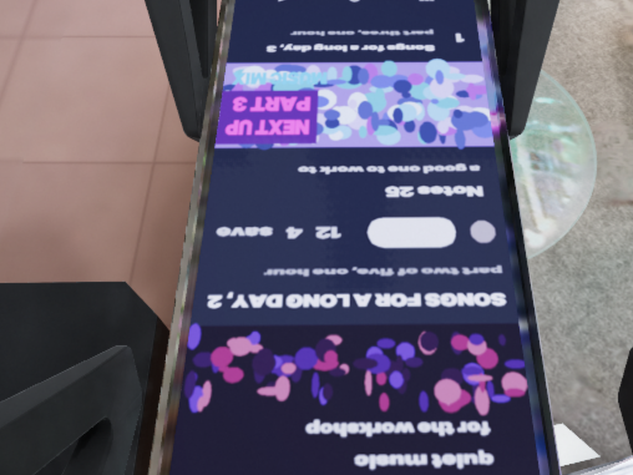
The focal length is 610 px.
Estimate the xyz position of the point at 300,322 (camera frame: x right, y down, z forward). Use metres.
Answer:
(-0.003, 0.017, 0.120)

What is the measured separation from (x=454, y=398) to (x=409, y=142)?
6.1 centimetres

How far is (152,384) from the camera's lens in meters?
0.937

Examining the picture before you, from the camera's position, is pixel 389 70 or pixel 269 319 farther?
pixel 389 70

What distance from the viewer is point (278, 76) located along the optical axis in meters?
0.155

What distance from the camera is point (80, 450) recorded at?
112mm

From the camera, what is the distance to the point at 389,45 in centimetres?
15.9

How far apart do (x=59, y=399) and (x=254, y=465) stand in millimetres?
34

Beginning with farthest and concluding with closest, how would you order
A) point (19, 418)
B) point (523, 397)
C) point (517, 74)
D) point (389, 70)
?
point (389, 70), point (517, 74), point (523, 397), point (19, 418)

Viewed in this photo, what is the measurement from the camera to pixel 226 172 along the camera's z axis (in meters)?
0.140

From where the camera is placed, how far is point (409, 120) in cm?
14.5

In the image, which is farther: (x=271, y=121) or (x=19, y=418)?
(x=271, y=121)

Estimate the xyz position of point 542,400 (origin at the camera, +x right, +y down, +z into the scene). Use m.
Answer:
(0.041, 0.030, 0.107)

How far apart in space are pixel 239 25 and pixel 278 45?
13 mm

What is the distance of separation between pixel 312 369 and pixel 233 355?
15mm

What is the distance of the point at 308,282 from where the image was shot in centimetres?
12.4

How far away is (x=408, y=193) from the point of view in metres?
0.134
